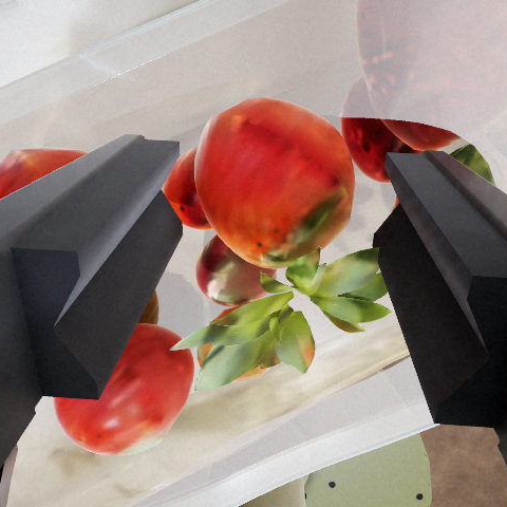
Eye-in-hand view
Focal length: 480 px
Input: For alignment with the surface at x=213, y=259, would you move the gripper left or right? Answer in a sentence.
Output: I'm going with left.
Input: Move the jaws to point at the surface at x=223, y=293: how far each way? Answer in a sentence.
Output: Move the gripper 15 millimeters to the left and 31 millimeters down.
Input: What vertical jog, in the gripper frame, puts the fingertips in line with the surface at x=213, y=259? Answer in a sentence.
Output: The TCP, moving up or down in gripper coordinates to center on the surface at x=213, y=259, needs to go 22 millimeters down.
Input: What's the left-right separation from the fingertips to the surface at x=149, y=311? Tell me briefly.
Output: Around 37 millimeters to the left.
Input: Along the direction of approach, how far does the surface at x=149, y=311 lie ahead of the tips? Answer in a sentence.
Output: It's 13 millimeters.
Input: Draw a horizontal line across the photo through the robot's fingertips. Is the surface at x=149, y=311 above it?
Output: No.
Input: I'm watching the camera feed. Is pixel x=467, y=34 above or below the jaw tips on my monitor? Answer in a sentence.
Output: Pixel x=467, y=34 appears above the jaw tips in the photo.
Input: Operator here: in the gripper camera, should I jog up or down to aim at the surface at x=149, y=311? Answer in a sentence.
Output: I'd say down.
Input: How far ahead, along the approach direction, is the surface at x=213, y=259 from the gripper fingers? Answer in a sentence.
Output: The surface at x=213, y=259 is 10 millimeters ahead.
